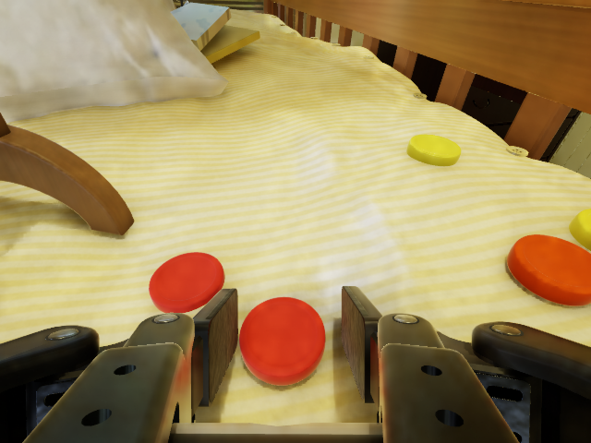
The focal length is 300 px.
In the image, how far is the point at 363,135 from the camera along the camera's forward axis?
223 millimetres

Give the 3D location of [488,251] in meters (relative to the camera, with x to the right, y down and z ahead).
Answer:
(0.088, 0.014, 0.135)

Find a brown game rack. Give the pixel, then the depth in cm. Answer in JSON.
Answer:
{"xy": [100, 197], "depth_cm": 14.9}

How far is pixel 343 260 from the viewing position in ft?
0.450

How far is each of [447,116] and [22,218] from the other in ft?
1.010

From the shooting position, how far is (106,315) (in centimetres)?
12.5

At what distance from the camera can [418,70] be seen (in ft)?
3.595

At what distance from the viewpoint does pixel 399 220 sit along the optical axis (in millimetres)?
147

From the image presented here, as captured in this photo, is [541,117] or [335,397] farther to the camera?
[541,117]

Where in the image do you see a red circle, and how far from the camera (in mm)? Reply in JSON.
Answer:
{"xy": [297, 328], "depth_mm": 112}

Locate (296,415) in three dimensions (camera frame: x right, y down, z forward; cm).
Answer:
(0.0, 6.4, 9.7)

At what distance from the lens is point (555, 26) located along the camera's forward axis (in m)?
0.207

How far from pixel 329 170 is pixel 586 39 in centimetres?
18.7

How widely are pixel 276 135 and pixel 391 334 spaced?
198mm

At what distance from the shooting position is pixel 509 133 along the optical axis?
0.255 m

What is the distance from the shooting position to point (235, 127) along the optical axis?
0.248 meters

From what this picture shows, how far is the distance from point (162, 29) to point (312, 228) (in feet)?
0.882

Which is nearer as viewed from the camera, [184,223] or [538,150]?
[184,223]

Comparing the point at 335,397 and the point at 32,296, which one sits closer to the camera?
the point at 335,397
